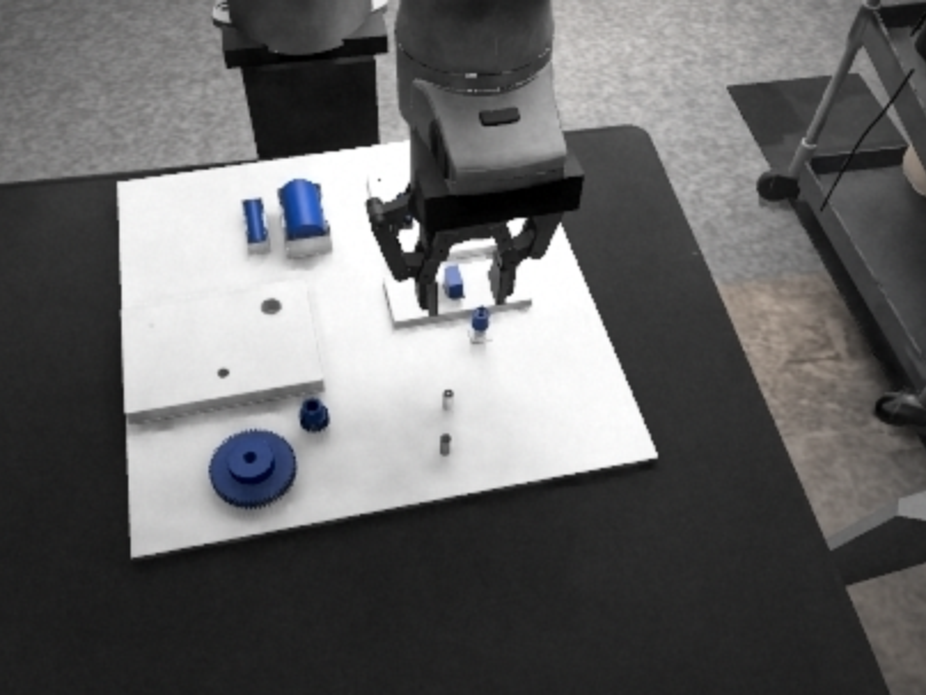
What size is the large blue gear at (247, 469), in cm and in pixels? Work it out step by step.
Real size ~ 6.3 cm
Edge pixels: (209, 469), (297, 469)
Size in the image = 297 - 209 = 88 px
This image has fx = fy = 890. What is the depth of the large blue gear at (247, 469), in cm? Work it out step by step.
Distance from the camera = focal length * real size / size in the image = 890 * 6.3 / 88 = 63.7 cm
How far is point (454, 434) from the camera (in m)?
0.668
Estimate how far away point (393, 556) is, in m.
0.620
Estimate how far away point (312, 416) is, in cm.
65.5
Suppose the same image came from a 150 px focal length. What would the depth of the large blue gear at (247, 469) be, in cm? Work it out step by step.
Distance from the camera = focal length * real size / size in the image = 150 * 6.3 / 88 = 10.7 cm
